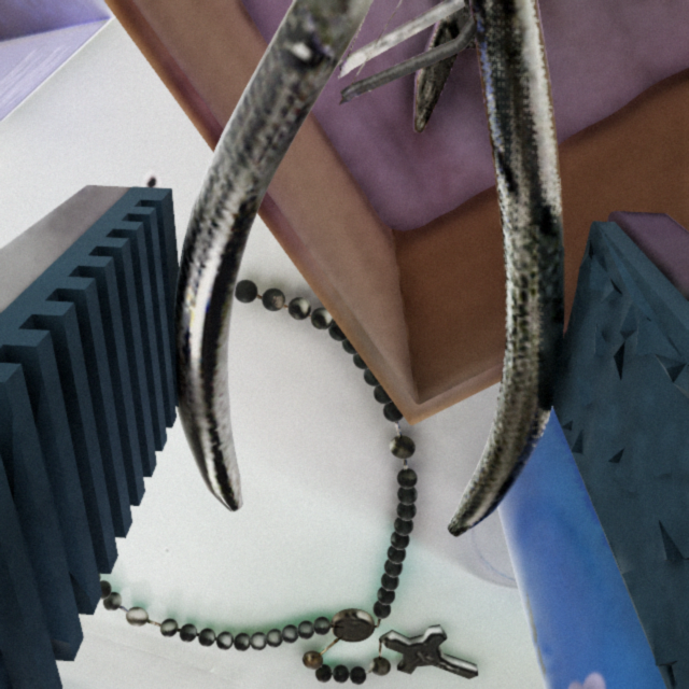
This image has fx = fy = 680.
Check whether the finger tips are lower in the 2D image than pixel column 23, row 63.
Yes.
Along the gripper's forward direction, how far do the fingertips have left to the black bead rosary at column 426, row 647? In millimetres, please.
Around 126 millimetres forward.
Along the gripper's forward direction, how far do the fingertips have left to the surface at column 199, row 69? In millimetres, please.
Around 34 millimetres forward.
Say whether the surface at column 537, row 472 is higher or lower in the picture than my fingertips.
In the picture, the surface at column 537, row 472 appears lower than the fingertips.
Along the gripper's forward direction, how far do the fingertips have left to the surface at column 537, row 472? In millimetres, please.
Around 100 millimetres forward.
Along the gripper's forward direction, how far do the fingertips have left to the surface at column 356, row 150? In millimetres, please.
Around 99 millimetres forward.
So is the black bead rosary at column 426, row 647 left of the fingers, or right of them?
Right, I think.
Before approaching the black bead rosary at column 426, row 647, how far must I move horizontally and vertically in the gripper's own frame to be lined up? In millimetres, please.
Shift 29 millimetres to the right and 227 millimetres down.
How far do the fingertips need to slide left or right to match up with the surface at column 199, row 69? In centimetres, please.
Around 2.4 centimetres to the left.
